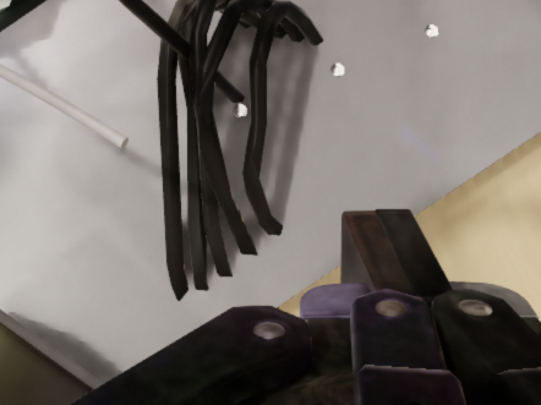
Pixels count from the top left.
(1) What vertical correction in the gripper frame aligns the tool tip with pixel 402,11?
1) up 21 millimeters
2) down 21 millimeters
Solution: 1)
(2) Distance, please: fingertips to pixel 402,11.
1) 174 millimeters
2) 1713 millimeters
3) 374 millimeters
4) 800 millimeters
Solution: 1)
